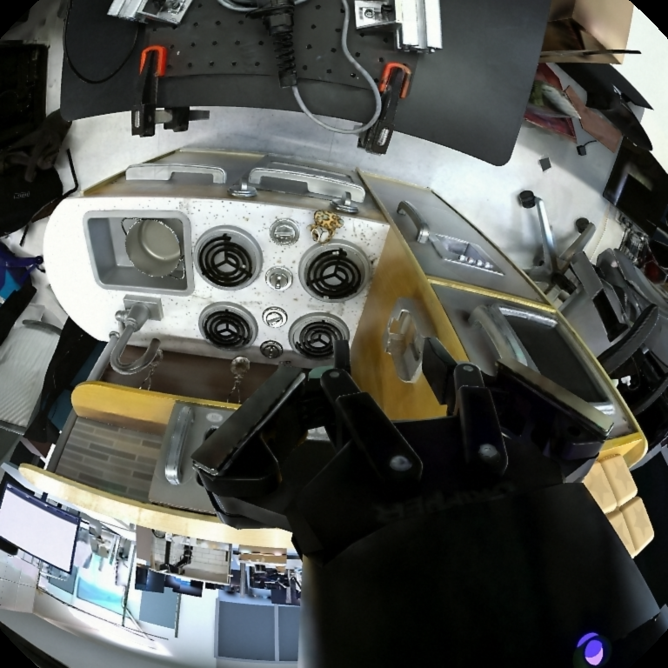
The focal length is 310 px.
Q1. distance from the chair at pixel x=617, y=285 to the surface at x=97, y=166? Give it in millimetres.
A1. 1872

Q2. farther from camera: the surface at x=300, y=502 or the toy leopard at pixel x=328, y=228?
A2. toy leopard at pixel x=328, y=228

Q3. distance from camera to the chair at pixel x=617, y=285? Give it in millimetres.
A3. 670

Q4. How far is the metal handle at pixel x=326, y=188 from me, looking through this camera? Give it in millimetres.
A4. 583

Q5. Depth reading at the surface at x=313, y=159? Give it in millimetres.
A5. 887

